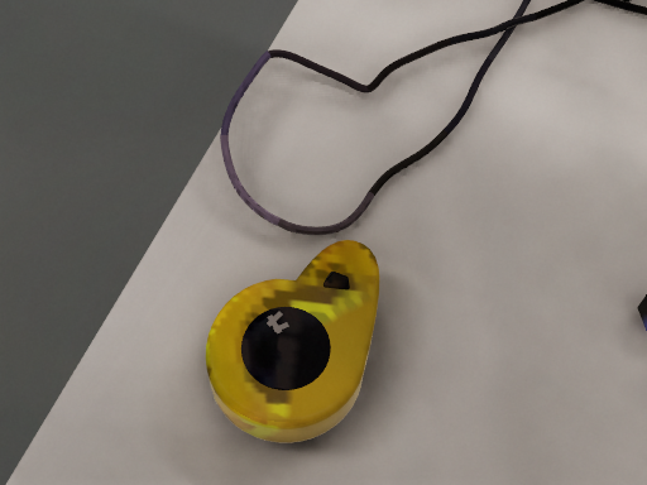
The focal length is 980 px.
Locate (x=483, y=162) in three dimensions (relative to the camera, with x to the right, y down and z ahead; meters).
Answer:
(0.055, -0.028, 0.337)

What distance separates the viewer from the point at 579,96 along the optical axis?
0.352 metres

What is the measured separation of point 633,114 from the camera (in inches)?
13.74

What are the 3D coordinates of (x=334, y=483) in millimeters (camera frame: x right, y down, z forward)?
(3, 69, 283)

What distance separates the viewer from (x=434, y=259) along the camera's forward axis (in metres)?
0.319

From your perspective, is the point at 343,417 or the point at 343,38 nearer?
the point at 343,417

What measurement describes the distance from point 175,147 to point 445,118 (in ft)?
3.116

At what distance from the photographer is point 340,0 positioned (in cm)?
37.0

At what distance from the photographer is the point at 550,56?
0.361 metres

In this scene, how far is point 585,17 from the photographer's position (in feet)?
1.214

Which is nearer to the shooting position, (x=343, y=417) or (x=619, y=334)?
(x=343, y=417)

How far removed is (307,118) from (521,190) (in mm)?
78

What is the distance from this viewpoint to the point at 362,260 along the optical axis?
29.7 cm

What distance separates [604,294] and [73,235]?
0.967m

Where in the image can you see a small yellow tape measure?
(278, 385)

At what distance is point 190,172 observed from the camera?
124.5cm

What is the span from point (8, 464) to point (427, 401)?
2.861 ft

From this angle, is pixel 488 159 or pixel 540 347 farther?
pixel 488 159
